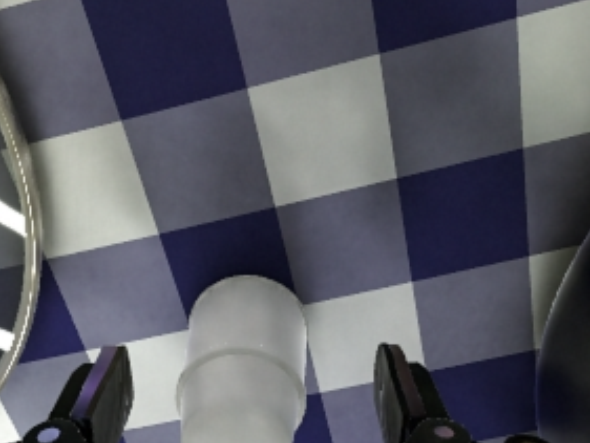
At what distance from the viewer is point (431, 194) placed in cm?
19.9

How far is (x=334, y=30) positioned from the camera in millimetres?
182

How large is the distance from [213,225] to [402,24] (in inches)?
3.53

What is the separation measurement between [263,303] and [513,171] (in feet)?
0.319

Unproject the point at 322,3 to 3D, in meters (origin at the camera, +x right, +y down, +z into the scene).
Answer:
(0.008, -0.066, 0.179)

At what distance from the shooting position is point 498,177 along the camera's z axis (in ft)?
0.651

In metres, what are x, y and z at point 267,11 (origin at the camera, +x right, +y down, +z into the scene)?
(-0.009, -0.064, 0.179)

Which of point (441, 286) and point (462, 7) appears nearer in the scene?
point (462, 7)

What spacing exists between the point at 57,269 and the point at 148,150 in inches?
2.28

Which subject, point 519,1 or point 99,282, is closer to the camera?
point 519,1

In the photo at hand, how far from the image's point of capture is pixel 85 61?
0.181 metres

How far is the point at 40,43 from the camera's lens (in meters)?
0.178

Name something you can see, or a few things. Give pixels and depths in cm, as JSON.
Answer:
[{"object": "white container", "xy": [255, 414], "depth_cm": 14.1}]

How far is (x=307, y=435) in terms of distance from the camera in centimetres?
22.8

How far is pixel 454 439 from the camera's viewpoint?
4.83 inches

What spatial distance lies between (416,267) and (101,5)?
138 mm

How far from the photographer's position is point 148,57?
7.14 inches
